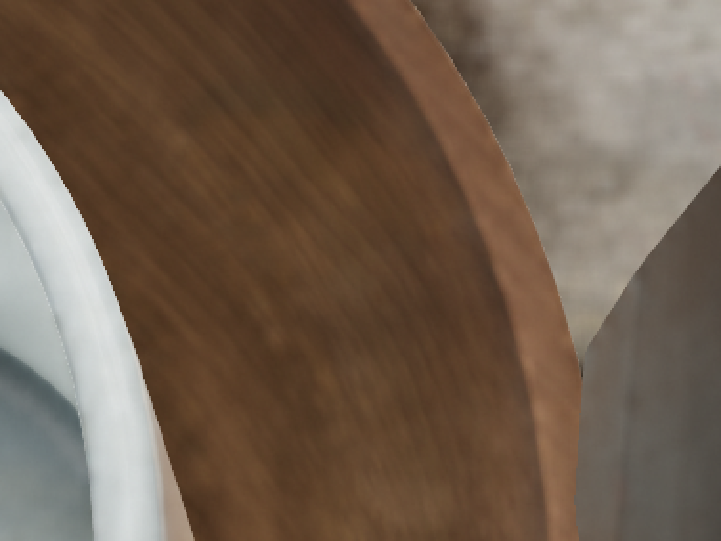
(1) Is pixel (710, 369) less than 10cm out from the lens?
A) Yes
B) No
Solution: A) Yes
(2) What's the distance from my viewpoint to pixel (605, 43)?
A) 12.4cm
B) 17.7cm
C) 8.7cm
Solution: B) 17.7cm
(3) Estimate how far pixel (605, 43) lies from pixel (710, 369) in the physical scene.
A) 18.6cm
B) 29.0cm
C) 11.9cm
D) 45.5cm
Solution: C) 11.9cm
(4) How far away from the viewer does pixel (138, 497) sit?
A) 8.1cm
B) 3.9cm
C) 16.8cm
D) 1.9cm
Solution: A) 8.1cm
